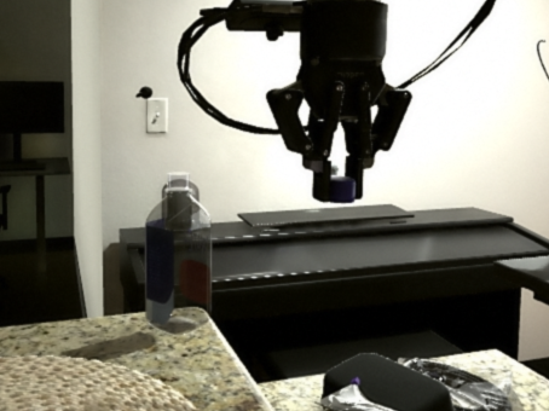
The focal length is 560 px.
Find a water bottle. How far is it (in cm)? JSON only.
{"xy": [177, 285], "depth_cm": 61.9}
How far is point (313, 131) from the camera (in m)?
0.51
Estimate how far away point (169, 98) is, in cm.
187.8
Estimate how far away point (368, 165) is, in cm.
51.1
